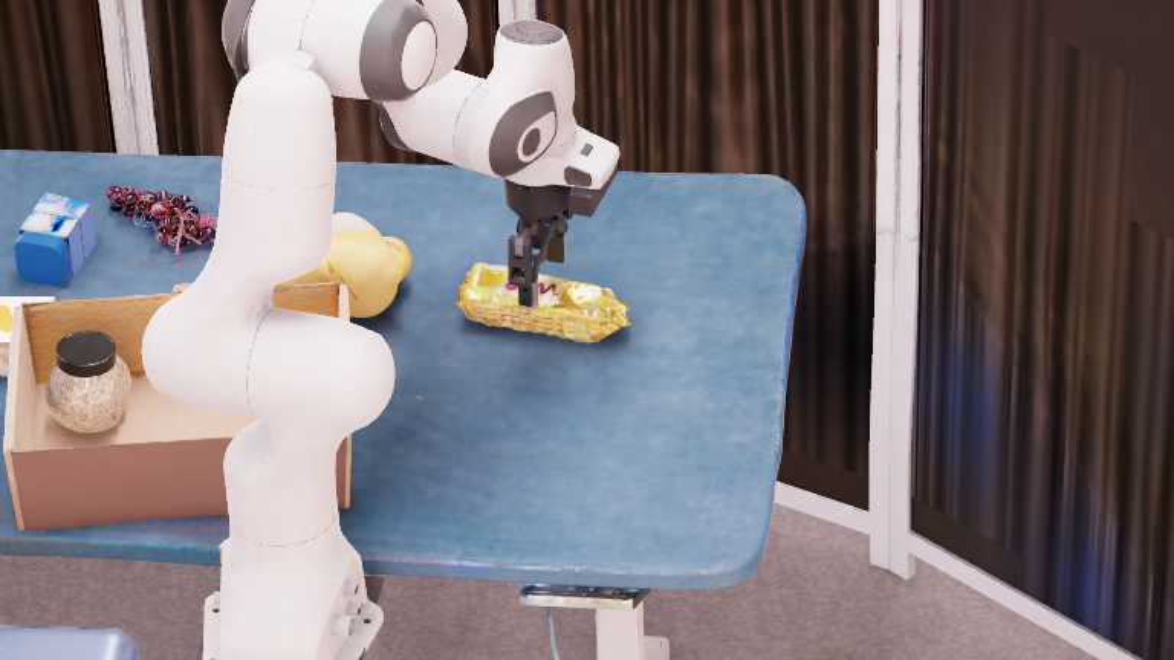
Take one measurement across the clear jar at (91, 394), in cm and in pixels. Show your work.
Real size: about 9.3 cm
Edge pixels: (45, 399), (129, 391)
Size in pixels = sqrt((129 - 45)^2 + (399 - 391)^2) = 84 px
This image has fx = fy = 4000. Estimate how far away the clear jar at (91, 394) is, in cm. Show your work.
Distance from the camera = focal length * real size / size in pixels = 4000 * 9.3 / 84 = 442.9 cm
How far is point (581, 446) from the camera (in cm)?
436.0
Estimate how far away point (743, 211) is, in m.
4.690
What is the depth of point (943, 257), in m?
4.922
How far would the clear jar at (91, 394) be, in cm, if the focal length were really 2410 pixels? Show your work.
Distance from the camera = focal length * real size / size in pixels = 2410 * 9.3 / 84 = 266.8 cm
